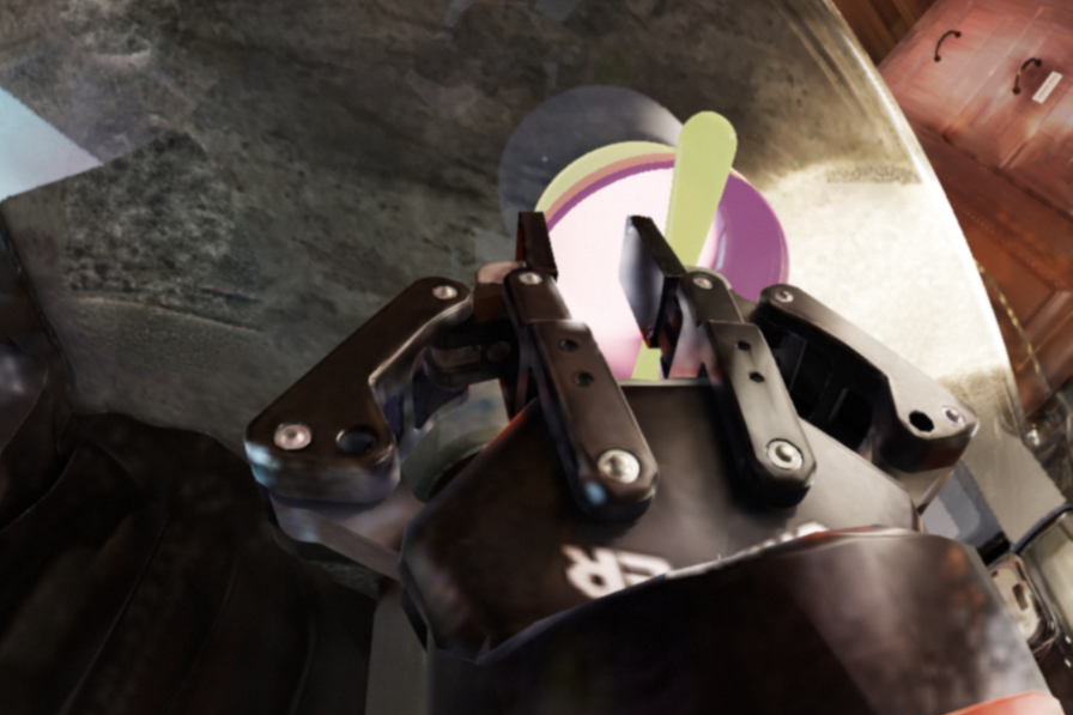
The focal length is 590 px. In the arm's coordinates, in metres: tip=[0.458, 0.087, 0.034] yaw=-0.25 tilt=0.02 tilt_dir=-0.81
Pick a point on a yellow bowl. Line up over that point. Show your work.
Yellow bowl: at (586, 162)
Going straight down, the gripper lands at: (536, 133)
Gap right in the picture ≈ 0.017 m
Gap up in the picture ≈ -0.004 m
Picture right, in the arm's axes = (cos(yaw), sin(yaw)) = (cos(-0.25), sin(-0.25)) = (0.969, -0.247)
Picture up, in the arm's axes = (-sin(yaw), cos(yaw)) = (0.247, 0.969)
Move = gap right · picture right + gap up · picture up = 0.017 · (0.969, -0.247) + (-0.004) · (0.247, 0.969) = (0.015, -0.008) m
New position = tip + move = (0.458, 0.087) + (0.015, -0.008) = (0.473, 0.079) m
Distance to move = √(0.015² + (-0.008)²) = 0.017 m
Lined up to begin with (within 0.02 m)? 0.017 < 0.02, so yes
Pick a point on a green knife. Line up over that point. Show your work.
Green knife: at (687, 223)
Going straight down, the gripper lands at: (536, 133)
Gap right in the picture ≈ 0.049 m
Gap up in the picture ≈ -0.008 m
Picture right, in the arm's axes = (cos(yaw), sin(yaw)) = (cos(-0.25), sin(-0.25)) = (0.969, -0.247)
Picture up, in the arm's axes = (-sin(yaw), cos(yaw)) = (0.247, 0.969)
Move = gap right · picture right + gap up · picture up = 0.049 · (0.969, -0.247) + (-0.008) · (0.247, 0.969) = (0.046, -0.020) m
New position = tip + move = (0.458, 0.087) + (0.046, -0.020) = (0.504, 0.067) m
Distance to move = √(0.046² + (-0.020)²) = 0.050 m
Lined up to begin with (within 0.02 m)? 0.050 ≥ 0.02, so no
